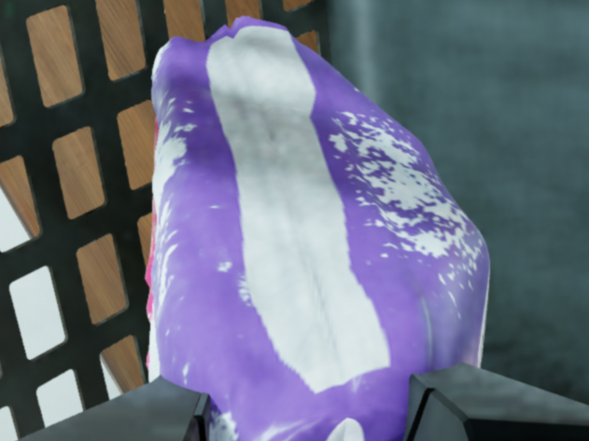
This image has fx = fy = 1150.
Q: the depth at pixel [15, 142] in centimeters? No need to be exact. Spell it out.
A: thirty centimetres
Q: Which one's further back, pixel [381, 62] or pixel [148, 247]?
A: pixel [148, 247]
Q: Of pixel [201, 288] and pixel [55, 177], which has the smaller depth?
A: pixel [201, 288]
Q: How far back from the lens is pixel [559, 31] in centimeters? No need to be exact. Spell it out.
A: thirty-four centimetres
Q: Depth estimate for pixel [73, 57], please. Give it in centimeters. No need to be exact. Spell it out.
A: fifty-five centimetres
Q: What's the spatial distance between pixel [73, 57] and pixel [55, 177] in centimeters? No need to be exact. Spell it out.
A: twenty-four centimetres
